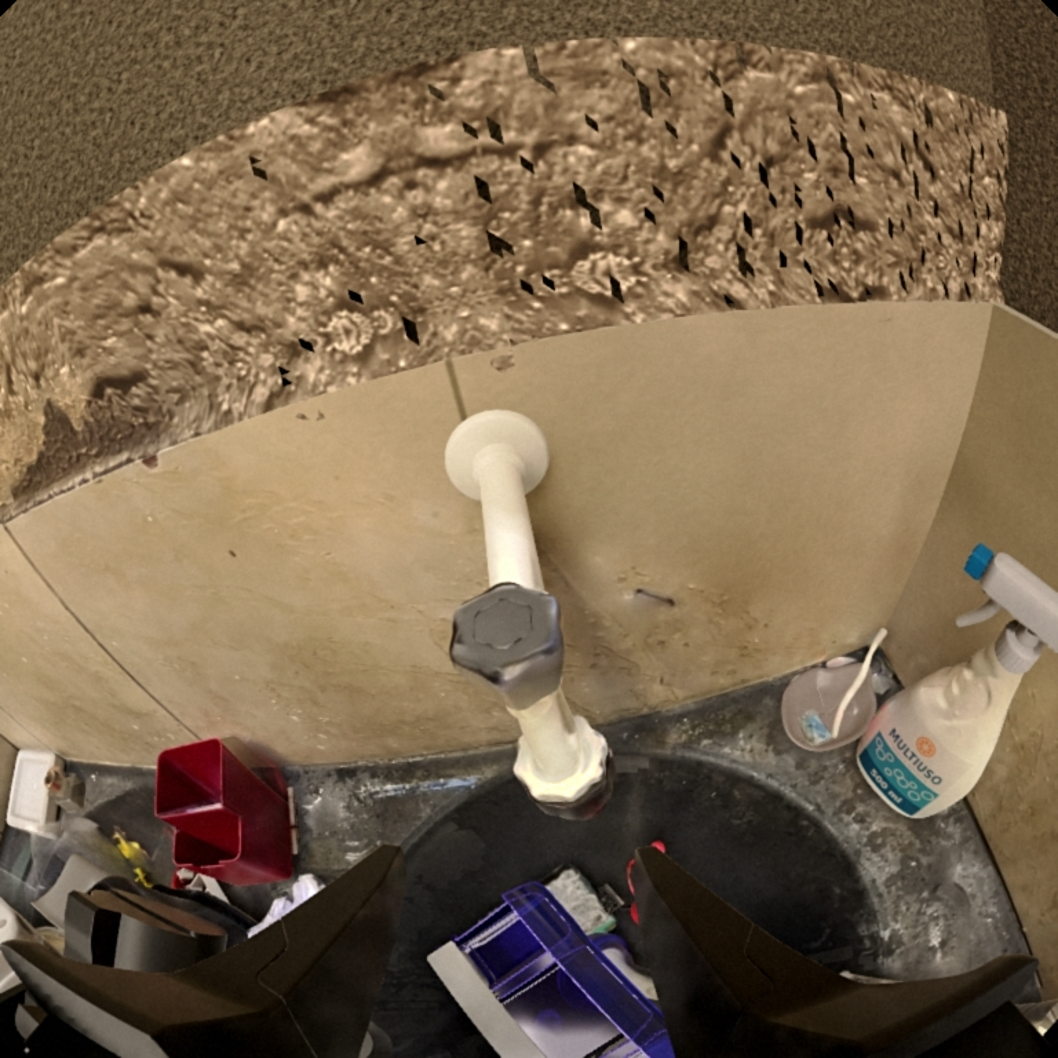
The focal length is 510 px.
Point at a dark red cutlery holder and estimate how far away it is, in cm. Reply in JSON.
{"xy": [241, 834], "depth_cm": 32.2}
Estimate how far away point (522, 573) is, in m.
0.175
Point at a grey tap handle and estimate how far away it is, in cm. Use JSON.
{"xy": [507, 641], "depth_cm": 12.1}
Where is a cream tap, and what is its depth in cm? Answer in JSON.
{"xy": [511, 464], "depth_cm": 23.1}
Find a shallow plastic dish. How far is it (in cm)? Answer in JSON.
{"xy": [814, 700], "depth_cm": 40.8}
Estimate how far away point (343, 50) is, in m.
0.134
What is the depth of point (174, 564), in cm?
26.7
